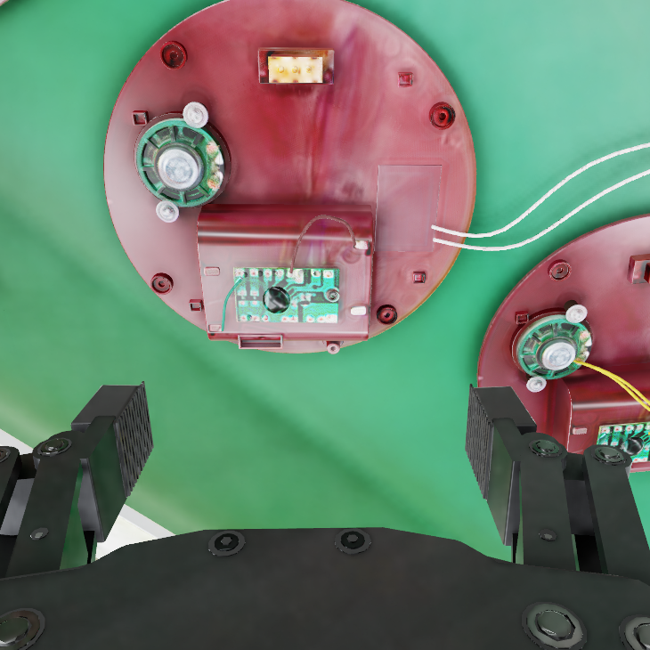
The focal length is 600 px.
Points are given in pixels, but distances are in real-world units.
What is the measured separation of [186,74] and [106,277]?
0.084m

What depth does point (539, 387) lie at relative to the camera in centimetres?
23.7

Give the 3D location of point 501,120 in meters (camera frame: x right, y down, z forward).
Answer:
(0.059, -0.068, 0.197)

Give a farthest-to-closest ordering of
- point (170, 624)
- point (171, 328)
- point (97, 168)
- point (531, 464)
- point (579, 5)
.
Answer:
point (171, 328) > point (97, 168) > point (579, 5) > point (531, 464) > point (170, 624)

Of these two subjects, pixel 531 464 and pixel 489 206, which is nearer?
pixel 531 464

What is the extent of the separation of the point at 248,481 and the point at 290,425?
1.58 inches

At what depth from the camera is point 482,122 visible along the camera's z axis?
0.197 meters

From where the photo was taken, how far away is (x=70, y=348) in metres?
0.243

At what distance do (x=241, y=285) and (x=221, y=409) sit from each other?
7.9cm

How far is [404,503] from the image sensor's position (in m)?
0.291

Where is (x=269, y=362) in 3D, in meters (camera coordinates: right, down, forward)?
(-0.023, 0.016, 0.247)

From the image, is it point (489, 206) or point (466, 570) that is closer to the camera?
point (466, 570)

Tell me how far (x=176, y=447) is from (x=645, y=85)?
0.230 meters

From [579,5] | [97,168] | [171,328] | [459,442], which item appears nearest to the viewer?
[579,5]

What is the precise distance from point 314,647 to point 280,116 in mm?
161

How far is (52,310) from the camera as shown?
0.767 feet

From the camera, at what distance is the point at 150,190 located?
0.196 m

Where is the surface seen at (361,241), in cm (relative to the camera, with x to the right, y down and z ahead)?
(1.2, -2.7, 19.3)

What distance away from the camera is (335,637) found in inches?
2.55

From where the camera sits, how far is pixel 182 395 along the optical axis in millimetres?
256

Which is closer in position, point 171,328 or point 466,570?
point 466,570

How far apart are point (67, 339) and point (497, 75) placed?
18.7cm

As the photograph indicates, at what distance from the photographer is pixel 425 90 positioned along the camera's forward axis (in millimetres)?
185
